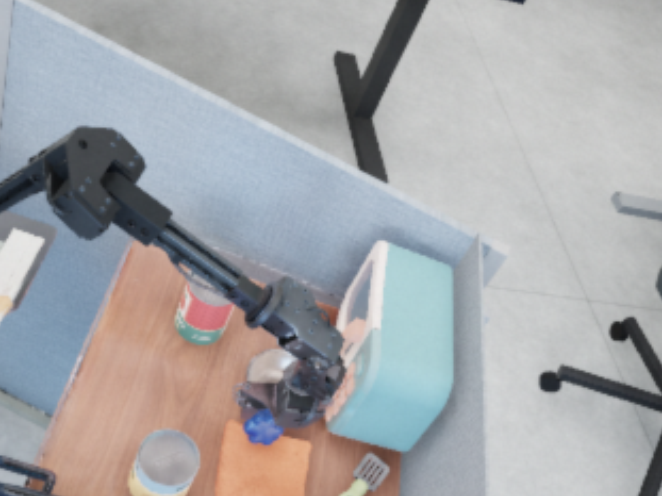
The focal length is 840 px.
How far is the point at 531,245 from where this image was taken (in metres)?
2.58

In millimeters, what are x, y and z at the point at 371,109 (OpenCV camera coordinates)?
(128, -439, 2653)

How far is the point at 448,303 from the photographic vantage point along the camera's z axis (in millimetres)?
1029

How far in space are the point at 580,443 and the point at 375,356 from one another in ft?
4.43

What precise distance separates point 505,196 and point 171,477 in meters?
2.03

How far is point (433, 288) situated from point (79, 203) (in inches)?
19.37

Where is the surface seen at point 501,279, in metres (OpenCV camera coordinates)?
(0.489, 0.091, 2.424)

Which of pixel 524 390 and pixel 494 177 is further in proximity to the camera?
pixel 494 177

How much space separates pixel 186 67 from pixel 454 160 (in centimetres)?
91.3

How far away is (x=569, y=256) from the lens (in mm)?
2615

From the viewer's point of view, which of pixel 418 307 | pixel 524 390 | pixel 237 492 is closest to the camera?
pixel 237 492

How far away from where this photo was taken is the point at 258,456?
0.96m

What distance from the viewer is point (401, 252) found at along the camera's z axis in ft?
3.49

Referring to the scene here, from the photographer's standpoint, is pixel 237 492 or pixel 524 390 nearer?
pixel 237 492

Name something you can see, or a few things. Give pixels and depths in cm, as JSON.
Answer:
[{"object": "orange towel", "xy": [245, 480], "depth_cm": 93.6}]

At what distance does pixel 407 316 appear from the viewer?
3.246 feet

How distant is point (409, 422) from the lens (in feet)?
3.19

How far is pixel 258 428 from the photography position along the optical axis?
3.127 feet
